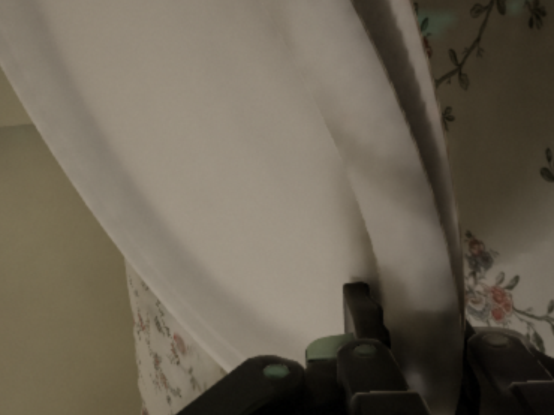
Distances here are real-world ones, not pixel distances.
From the point at (243,217) to the point at (467,200) it is 12.1 centimeters.
The point at (2,81) sits 79.9 centimeters from the camera.
Between the point at (50,23) and the point at (54,331), the distance is 88.2 centimeters.
Depth-wise, the point at (54,331) exceeds the point at (243,217) by 83.1 centimeters.
From the viewpoint of this photo, the point at (387,207) is 10.0 centimeters away.
